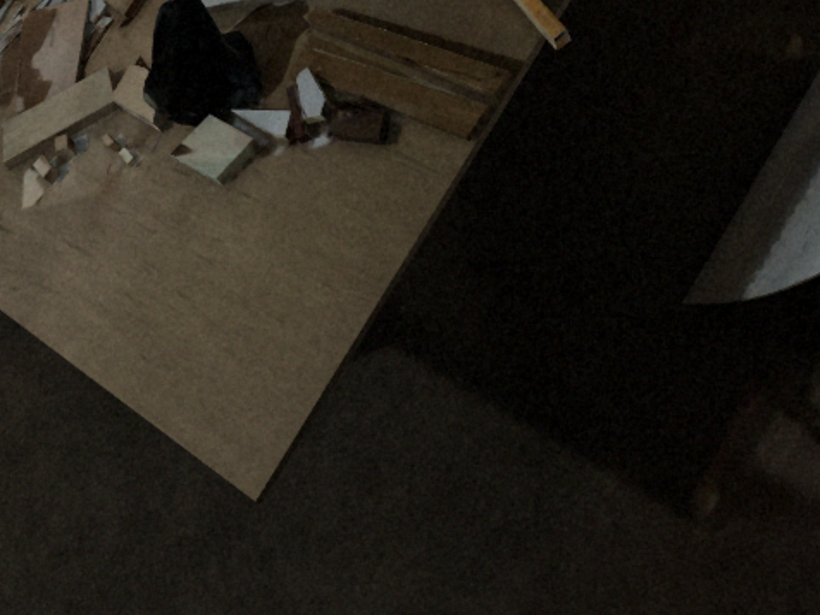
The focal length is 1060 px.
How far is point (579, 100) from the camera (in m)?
2.29
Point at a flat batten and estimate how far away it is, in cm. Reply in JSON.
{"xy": [443, 105], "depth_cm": 153.1}
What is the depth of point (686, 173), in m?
2.13
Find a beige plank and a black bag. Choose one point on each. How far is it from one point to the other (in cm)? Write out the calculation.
Beige plank: at (73, 105), depth ~ 182.4 cm
Black bag: at (180, 52), depth ~ 164.7 cm
Gap across the image ~ 22.5 cm
Depth gap = 182.4 - 164.7 = 17.7 cm
Straight-line distance = sqrt(gap across the image**2 + depth gap**2) = sqrt(22.5**2 + 17.7**2) = 28.6 cm
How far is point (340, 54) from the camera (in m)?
1.66
